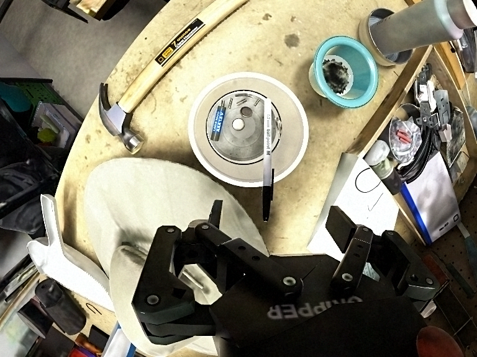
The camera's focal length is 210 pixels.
Along the line the hand is pointing, how far ahead of the fingertips does the blue container near x=366, y=77 lie? Round it. 0.06 m
Q: lateral offset of the white rectangular packet near x=434, y=215 from the end effector's fingertips. Round it. Right 0.32 m
Work out where to send the fingers, relative to themselves, to reach the hammer near x=181, y=41. Round it. Left 0.10 m, up 0.16 m and forward 0.09 m
How far left or right of the fingertips is the blue container near x=366, y=77? Round it. Right 0.12 m
How far ahead of the fingertips is the ballpoint pen near x=268, y=180, measured along the gripper's pointing direction? Round it. 0.04 m
Compute the distance from the fingertips to the spot at x=300, y=223. Round it. 0.16 m
